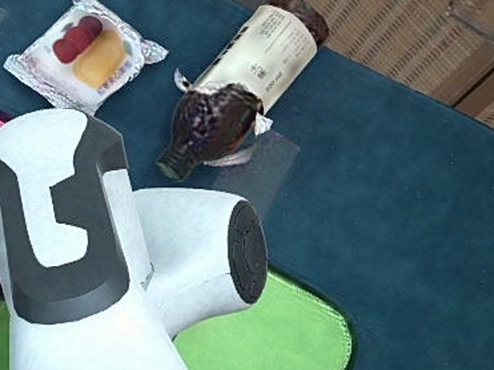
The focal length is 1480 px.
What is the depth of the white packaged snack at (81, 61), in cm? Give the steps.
Physical size ≈ 9.6 cm
Edge pixels: (46, 98), (122, 20)
Apparent size = √((122 − 46)² + (98 − 20)²) = 109 px
Depth = focal length × physical size ÷ apparent size = 1480 × 9.6 ÷ 109 = 130.3 cm
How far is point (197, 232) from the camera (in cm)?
95.3
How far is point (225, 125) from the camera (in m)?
1.224
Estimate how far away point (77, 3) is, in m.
1.273
